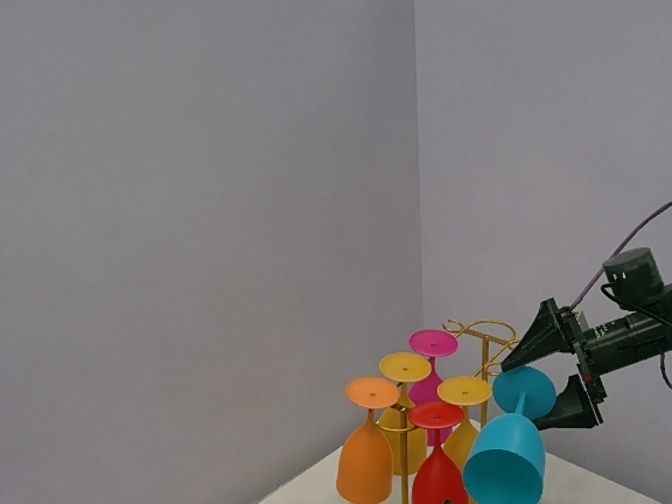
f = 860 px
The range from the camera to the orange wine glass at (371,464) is 1192 millimeters.
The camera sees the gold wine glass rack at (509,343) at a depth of 1290 millimeters.
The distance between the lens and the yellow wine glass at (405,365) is 1242 millimeters.
